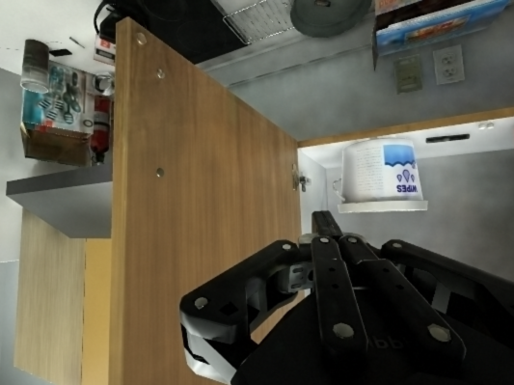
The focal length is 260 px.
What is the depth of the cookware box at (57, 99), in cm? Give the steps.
Physical size ≈ 42.2 cm
Opposite edges: (54, 163), (60, 63)
Size in the image = √((60 − 54)² + (163 − 63)²) = 100 px
Distance from the camera = focal length × physical size / size in the image = 260 × 42.2 / 100 = 109.7 cm
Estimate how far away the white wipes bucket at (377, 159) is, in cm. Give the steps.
Physical size ≈ 13.6 cm
Opposite edges: (375, 139), (378, 200)
Size in the image = √((378 − 375)² + (200 − 139)²) = 61 px
Distance from the camera = focal length × physical size / size in the image = 260 × 13.6 / 61 = 58.0 cm
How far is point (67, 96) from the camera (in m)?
1.134
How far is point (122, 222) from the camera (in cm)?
22.1
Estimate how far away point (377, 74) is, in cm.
89.0
